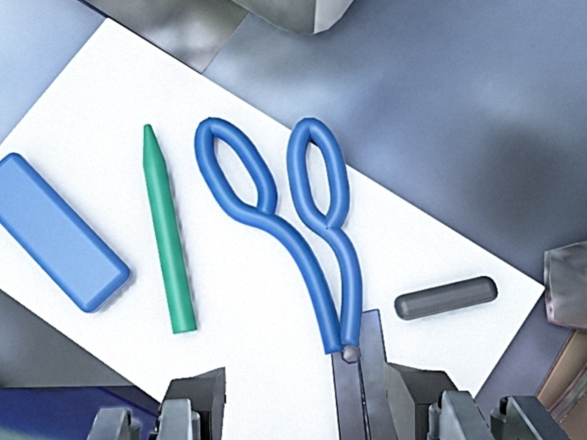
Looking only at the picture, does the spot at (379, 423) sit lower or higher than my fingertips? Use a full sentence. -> In the picture, the spot at (379, 423) appears lower than the fingertips.
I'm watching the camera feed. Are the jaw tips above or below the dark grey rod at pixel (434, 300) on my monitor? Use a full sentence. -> The jaw tips appear below the dark grey rod at pixel (434, 300) in the shot.
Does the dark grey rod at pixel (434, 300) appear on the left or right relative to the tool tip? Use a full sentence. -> From the hand's current position, the dark grey rod at pixel (434, 300) is to the right.
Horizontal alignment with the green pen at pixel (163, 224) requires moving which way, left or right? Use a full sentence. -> Relative to the end effector, the green pen at pixel (163, 224) falls on the left.
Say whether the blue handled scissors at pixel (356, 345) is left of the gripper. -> no
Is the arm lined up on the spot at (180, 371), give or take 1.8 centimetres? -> no
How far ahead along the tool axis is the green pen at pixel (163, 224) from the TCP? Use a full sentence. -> Depth-wise, along the approach, the green pen at pixel (163, 224) lies in front of the fingers by 1.6 inches.
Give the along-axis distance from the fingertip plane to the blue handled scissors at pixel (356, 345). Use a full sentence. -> The approach depth from the fingertips to the blue handled scissors at pixel (356, 345) is about 1.1 inches.
